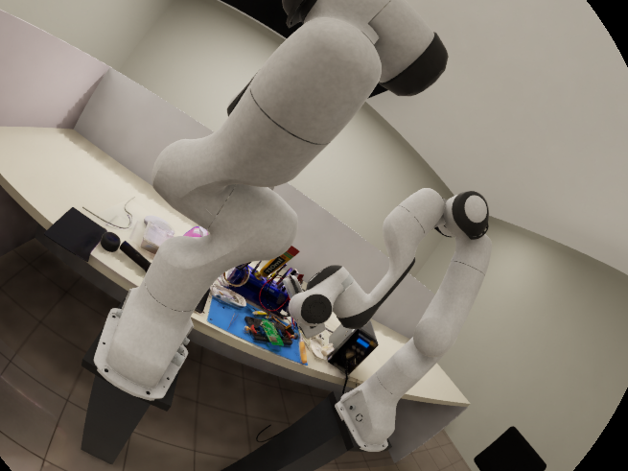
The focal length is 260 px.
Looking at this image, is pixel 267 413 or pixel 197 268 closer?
pixel 197 268

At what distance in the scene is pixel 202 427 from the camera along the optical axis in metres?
0.969

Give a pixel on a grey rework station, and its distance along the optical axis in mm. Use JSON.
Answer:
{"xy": [365, 339], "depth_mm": 830}

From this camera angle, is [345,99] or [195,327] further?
[195,327]

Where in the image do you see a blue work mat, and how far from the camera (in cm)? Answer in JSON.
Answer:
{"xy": [235, 328], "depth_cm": 68.8}

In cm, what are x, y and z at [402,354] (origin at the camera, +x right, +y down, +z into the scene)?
(24.5, 32.4, 62.3)

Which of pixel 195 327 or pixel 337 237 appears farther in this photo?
pixel 337 237

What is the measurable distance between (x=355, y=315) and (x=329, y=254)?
0.916 meters

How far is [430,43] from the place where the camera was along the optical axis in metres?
0.204

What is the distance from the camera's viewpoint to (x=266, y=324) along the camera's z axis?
78.7 cm

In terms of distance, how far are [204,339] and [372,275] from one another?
1.193 metres

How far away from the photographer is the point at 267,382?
162.0 cm

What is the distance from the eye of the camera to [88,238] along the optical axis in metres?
0.503

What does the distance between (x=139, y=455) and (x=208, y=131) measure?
1572 mm

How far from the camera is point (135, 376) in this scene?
298 millimetres

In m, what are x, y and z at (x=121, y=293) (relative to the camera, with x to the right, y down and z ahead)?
(-1.213, 0.381, 1.272)

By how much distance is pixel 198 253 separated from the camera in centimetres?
35.4

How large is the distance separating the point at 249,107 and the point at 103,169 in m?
1.124

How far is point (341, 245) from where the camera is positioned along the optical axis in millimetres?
1515
